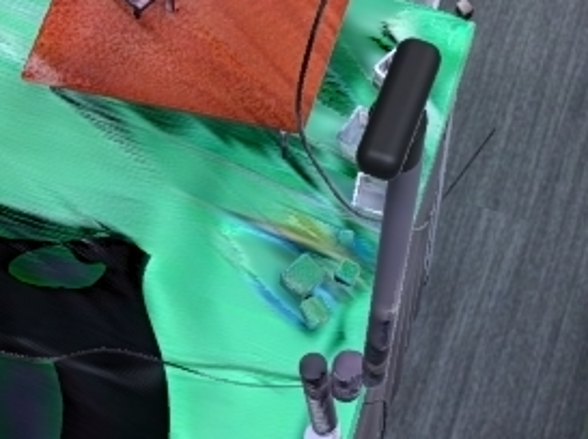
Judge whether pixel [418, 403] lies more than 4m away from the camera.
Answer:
No
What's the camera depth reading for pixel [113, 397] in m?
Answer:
1.97m
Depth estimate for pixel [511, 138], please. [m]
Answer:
3.01m
